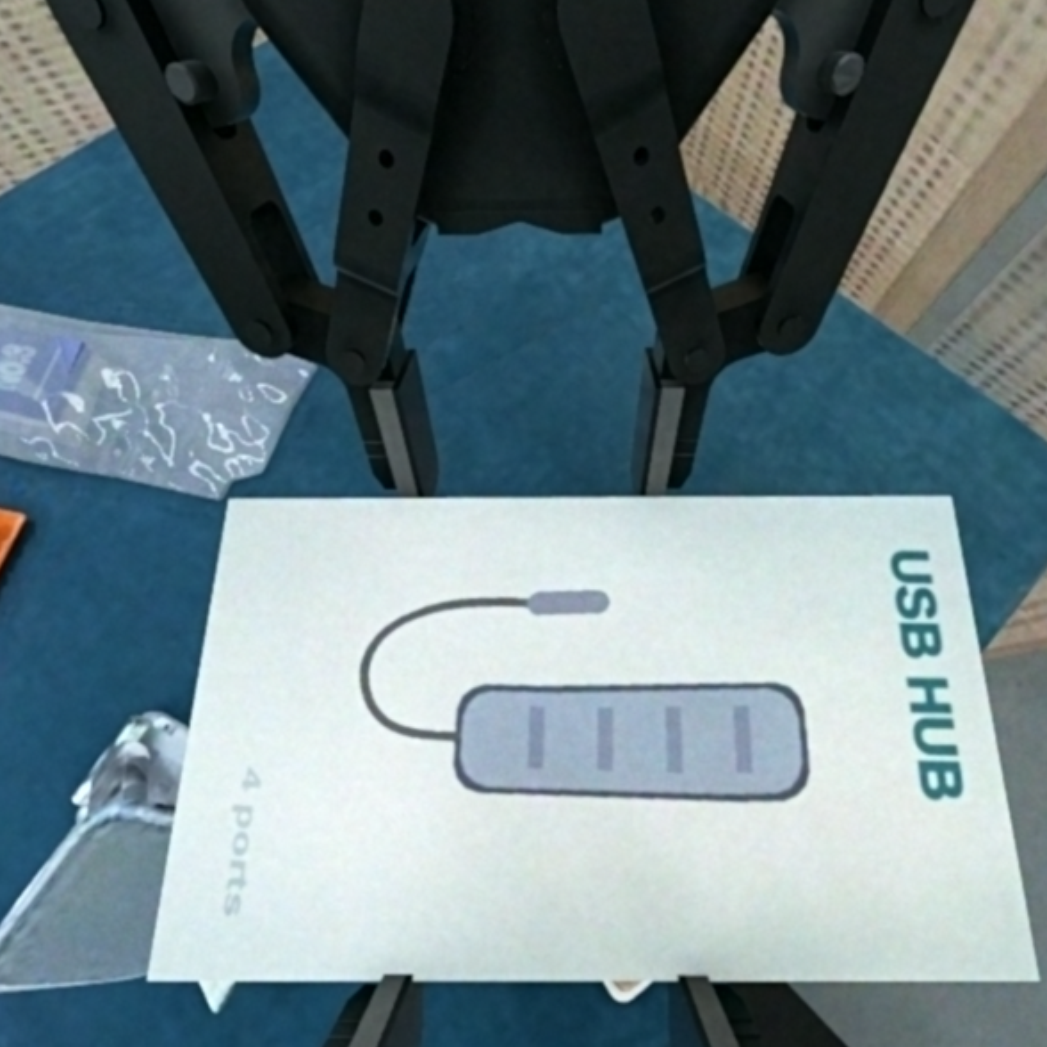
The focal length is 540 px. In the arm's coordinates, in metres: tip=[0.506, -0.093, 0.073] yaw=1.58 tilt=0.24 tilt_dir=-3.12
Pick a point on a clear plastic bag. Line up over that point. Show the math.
Clear plastic bag: pixel (63, 392)
Where the gripper would land: (550, 866)
Offset right in the picture ≈ -0.287 m
Offset up in the picture ≈ 0.255 m
Picture right, in the arm's axes = (cos(yaw), sin(yaw)) = (cos(1.58), sin(1.58)) = (-0.009, 1.000)
Picture up, in the arm's axes = (-sin(yaw), cos(yaw)) = (-1.000, -0.009)
Move = offset right × picture right + offset up × picture up = -0.287 × (-0.009, 1.000) + 0.255 × (-1.000, -0.009) = (-0.252, -0.289) m
New position = tip + move = (0.506, -0.093) + (-0.252, -0.289) = (0.254, -0.382) m
Distance to move = √((-0.252)² + (-0.289)²) = 0.383 m
Lined up before the move (within 0.02 m)? 0.383 ≥ 0.02, so no
